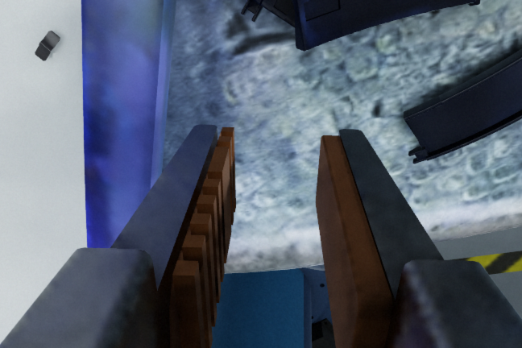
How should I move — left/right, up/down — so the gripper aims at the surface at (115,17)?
3.7 centimeters to the left and 2.1 centimeters up
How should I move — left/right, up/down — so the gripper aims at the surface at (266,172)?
0.4 centimeters to the left and 3.7 centimeters down
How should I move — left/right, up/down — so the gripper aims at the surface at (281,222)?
0.2 centimeters to the right and 5.9 centimeters down
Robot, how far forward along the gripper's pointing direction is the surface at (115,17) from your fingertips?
about 3.3 centimeters
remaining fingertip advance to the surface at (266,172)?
about 6.7 centimeters
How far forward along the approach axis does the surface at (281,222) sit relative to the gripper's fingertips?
about 6.7 centimeters
